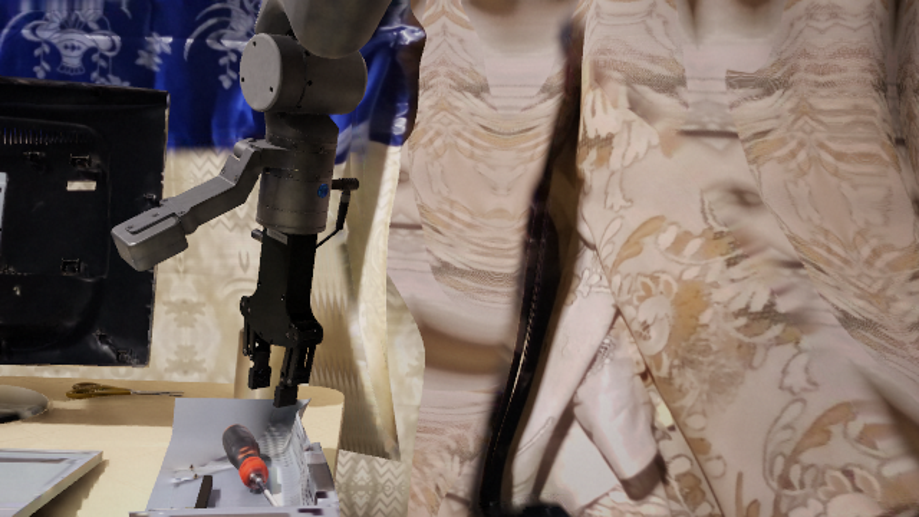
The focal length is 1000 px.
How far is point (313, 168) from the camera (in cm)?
77.8
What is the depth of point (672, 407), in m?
1.253
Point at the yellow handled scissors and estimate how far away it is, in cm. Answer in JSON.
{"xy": [99, 388], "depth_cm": 119.1}
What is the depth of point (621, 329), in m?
1.292
